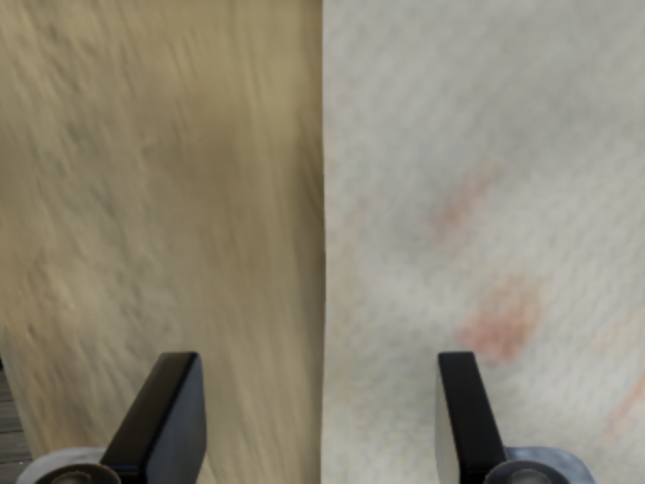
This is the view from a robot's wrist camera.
**Question:** Need depth of the spot at (382, 444) from the camera.
**Answer:** 170 mm

**Question:** What's the camera's distance to the spot at (17, 462)?
**Answer:** 1255 mm

**Question:** Which is the more distant of the spot at (0, 407) and the spot at (232, 184)?
**Answer:** the spot at (0, 407)

**Question:** How far into the scene is the spot at (429, 214), counting from the camera?
**Answer:** 151 mm

**Question:** The spot at (0, 407) is how far from the spot at (382, 444)?
**Answer:** 1204 mm

